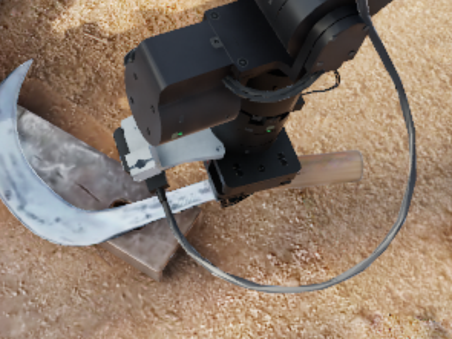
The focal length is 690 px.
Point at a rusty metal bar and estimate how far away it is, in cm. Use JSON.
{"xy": [52, 146], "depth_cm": 68.8}
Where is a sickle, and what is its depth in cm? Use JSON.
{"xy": [0, 112], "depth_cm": 70.0}
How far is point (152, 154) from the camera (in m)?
0.504
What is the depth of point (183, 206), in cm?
65.8
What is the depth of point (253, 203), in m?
0.695
